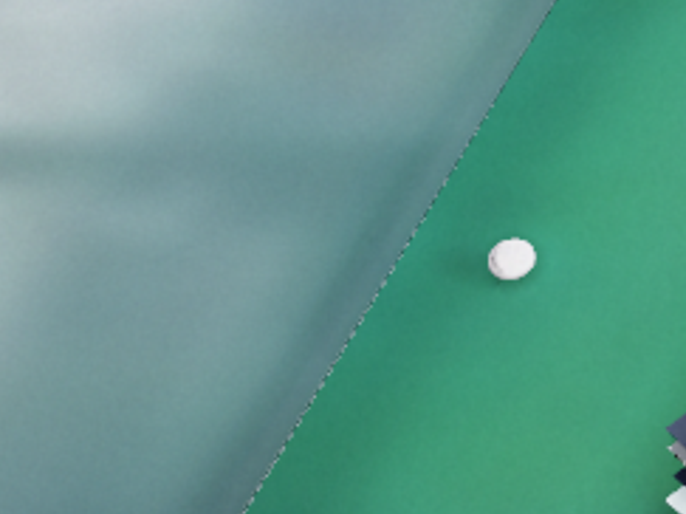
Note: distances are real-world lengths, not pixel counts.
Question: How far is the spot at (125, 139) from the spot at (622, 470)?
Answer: 0.41 m

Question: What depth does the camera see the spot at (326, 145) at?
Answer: 2.59 m

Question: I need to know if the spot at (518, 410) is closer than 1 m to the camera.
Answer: no

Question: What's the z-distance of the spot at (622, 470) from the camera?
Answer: 2.39 m

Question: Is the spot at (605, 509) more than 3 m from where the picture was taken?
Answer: no

